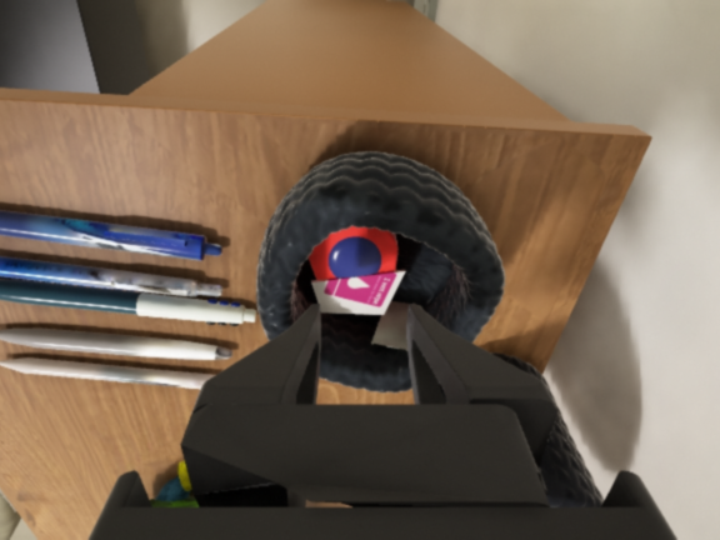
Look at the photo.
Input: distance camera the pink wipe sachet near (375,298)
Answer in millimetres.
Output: approximately 205mm
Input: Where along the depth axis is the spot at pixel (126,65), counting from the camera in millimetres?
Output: approximately 781mm
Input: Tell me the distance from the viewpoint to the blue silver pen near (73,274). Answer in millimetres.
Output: approximately 214mm
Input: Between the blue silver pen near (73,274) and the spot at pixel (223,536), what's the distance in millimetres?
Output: approximately 189mm
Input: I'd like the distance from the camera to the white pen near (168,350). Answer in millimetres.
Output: approximately 245mm
